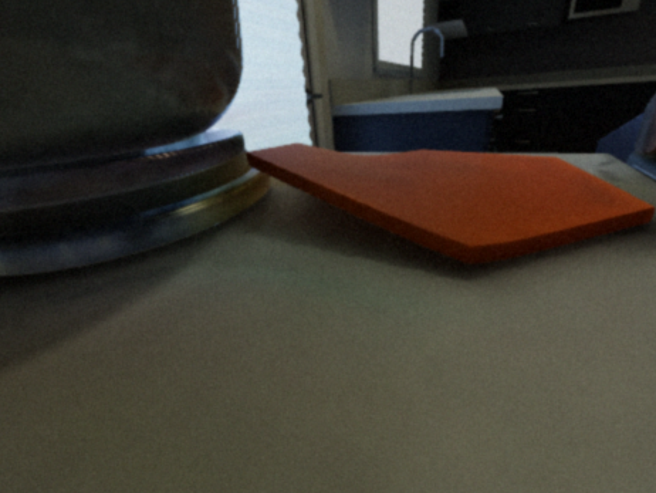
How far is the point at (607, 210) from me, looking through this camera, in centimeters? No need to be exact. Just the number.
11
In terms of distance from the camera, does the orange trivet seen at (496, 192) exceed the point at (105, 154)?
Yes.
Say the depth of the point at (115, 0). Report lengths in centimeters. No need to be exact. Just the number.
9
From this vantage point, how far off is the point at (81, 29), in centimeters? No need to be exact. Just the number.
8
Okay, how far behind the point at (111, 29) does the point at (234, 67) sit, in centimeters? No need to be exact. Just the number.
5
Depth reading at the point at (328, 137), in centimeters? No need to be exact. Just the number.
135
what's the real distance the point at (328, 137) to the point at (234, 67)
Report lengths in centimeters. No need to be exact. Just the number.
128
